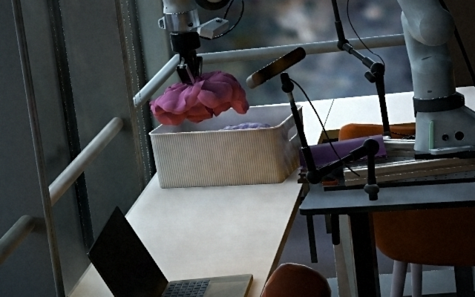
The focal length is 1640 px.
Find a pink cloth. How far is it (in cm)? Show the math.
Pixel: (176, 105)
Edge pixels: (150, 107), (244, 89)
Size in the image = √((244 − 150)² + (107 − 89)²) = 96 px
True size ≈ 24.7 cm
Distance from the camera = focal length × true size ÷ size in the image = 1640 × 24.7 ÷ 96 = 422.0 cm
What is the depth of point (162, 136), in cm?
452.7
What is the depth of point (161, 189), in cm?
456.4
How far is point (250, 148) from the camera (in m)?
4.462
